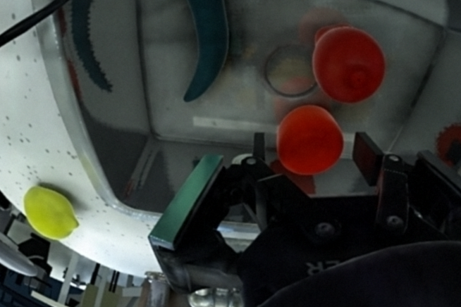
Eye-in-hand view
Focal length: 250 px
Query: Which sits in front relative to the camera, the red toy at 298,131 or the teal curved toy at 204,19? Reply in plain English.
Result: Weighing the red toy at 298,131 against the teal curved toy at 204,19 for camera distance, the nearer is the teal curved toy.
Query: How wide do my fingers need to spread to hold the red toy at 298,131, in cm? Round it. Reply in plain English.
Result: The real-world width of the red toy at 298,131 is close to 4 cm.
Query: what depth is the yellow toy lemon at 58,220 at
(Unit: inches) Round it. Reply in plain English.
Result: Looking through the camera, the yellow toy lemon at 58,220 is about 5 in away.
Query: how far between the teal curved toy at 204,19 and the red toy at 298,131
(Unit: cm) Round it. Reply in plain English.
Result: The segment joining the teal curved toy at 204,19 and the red toy at 298,131 has a length of 9 cm.
